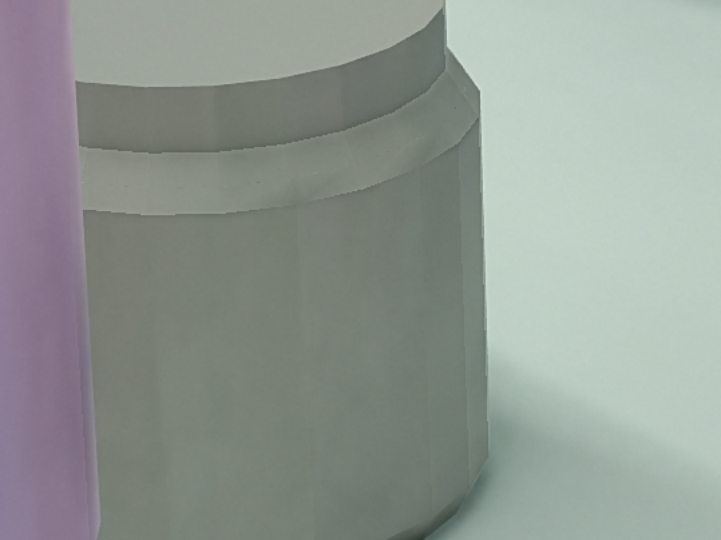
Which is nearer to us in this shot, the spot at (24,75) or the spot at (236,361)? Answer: the spot at (24,75)
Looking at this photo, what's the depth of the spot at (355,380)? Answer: roughly 40.8 cm
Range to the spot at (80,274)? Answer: roughly 27.6 cm
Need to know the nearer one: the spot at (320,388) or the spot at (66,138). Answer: the spot at (66,138)
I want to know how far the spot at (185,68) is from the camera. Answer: roughly 39.7 cm
